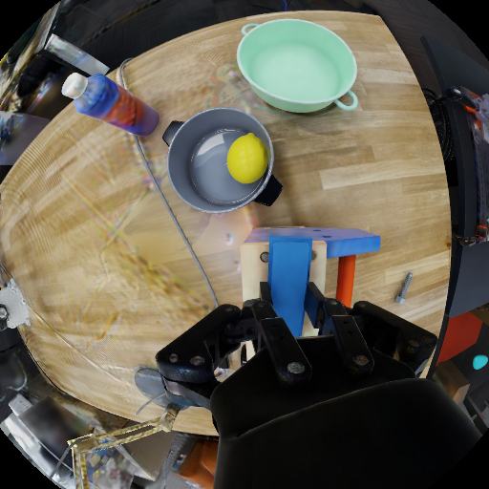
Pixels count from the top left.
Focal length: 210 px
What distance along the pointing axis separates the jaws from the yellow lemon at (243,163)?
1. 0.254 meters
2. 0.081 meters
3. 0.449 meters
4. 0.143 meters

2. 0.081 meters

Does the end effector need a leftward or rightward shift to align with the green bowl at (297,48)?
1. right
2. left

1. right

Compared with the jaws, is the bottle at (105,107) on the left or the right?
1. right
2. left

2. left

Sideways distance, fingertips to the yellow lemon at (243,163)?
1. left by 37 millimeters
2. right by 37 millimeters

1. left by 37 millimeters

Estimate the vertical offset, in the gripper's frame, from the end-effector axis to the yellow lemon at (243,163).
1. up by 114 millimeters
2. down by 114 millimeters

1. up by 114 millimeters

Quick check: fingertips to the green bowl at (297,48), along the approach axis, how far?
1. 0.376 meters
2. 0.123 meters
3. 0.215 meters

2. 0.123 meters

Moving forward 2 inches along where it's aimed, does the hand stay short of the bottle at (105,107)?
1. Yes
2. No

2. No

